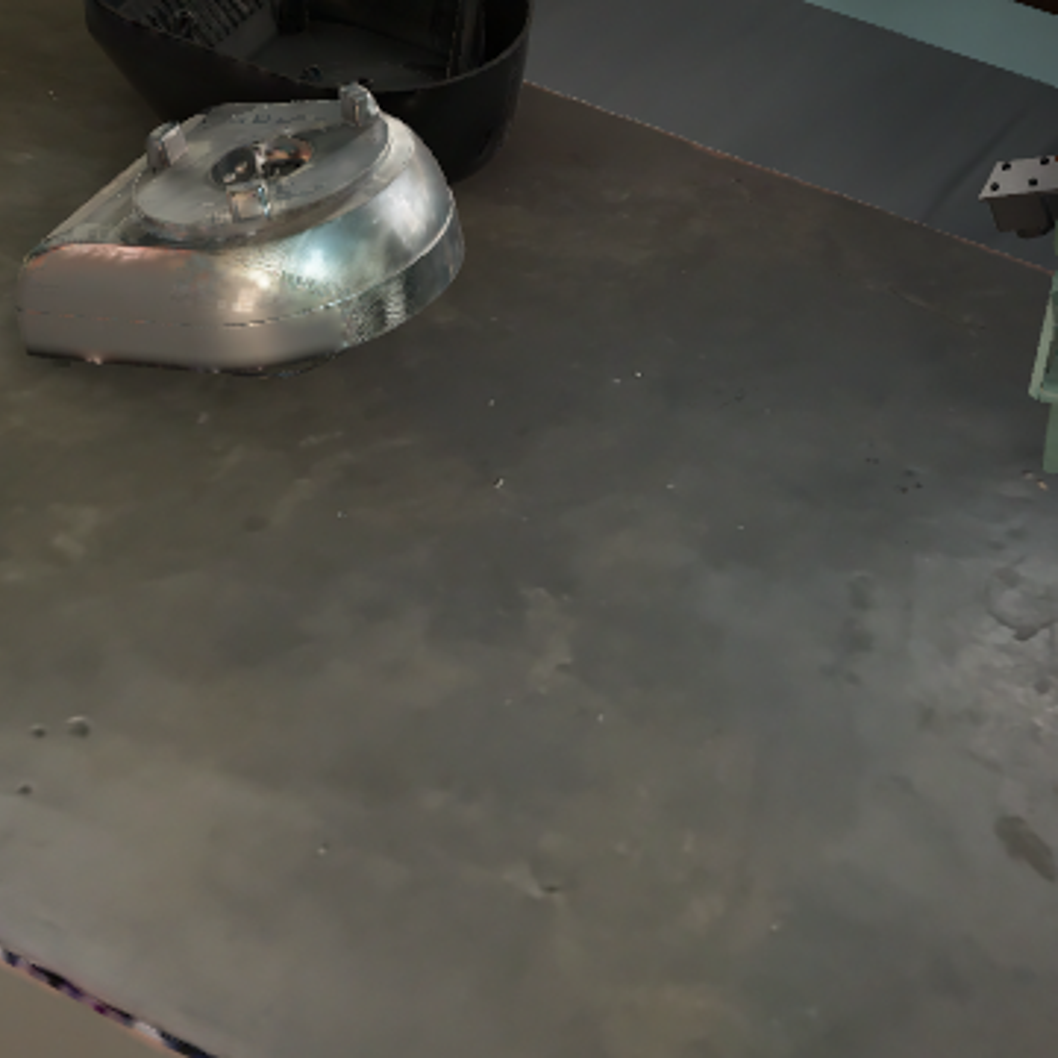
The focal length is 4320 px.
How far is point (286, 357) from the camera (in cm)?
176.2
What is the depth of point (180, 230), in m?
1.769
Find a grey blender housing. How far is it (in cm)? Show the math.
Pixel: (301, 216)
Endpoints: (17, 274), (456, 211)
Size in the image = sqrt((456 - 17)^2 + (274 - 211)^2) = 443 px
True size: about 18.6 cm
Depth = focal length * true size / size in the image = 4320 * 18.6 / 443 = 181.4 cm
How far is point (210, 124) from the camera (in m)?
1.865
